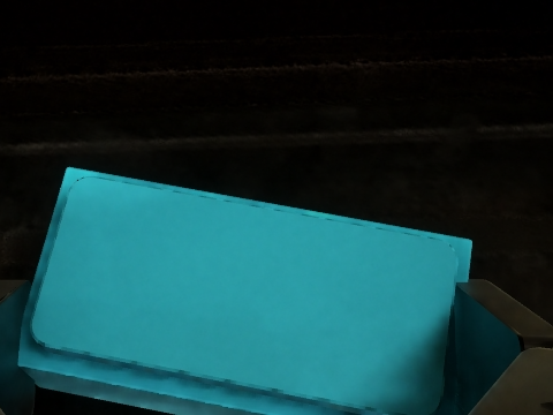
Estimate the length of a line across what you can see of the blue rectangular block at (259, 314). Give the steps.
Actual span: about 6.1 cm
Opposite edges: (34, 274), (455, 350)
Span in the image = sqrt((455 - 34)^2 + (350 - 274)^2) = 428 px
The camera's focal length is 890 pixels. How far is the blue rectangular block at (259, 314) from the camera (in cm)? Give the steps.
Depth = focal length * actual span / span in the image = 890 * 6.1 / 428 = 12.7 cm
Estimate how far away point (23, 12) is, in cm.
18.4
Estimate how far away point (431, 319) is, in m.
0.126
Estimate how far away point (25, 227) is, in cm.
16.7
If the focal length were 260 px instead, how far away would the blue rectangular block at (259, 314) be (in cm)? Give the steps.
Depth = focal length * actual span / span in the image = 260 * 6.1 / 428 = 3.7 cm
